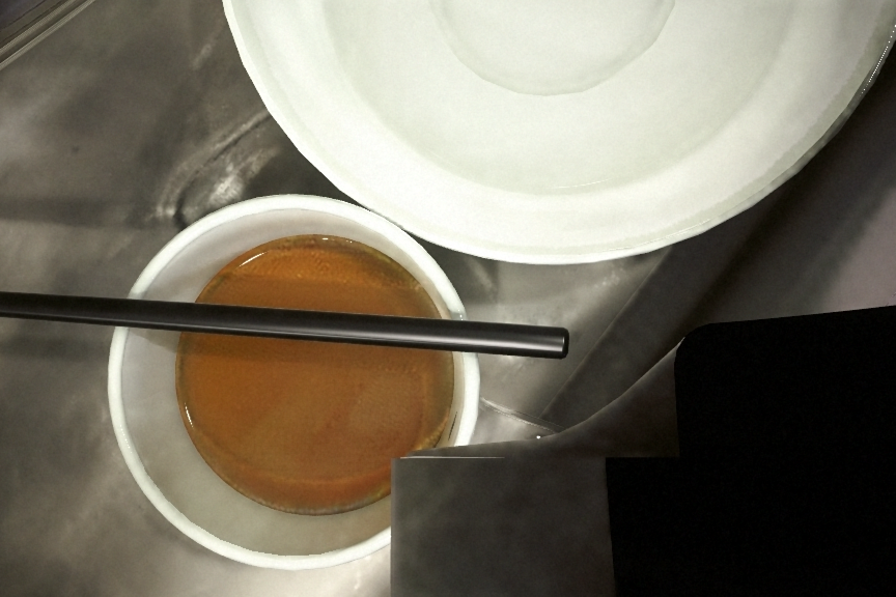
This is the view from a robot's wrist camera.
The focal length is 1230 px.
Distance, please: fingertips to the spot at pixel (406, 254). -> Looks like 0.202 metres.
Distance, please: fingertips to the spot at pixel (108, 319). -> Looks like 0.204 metres.
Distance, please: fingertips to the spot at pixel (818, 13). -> Looks like 0.270 metres.
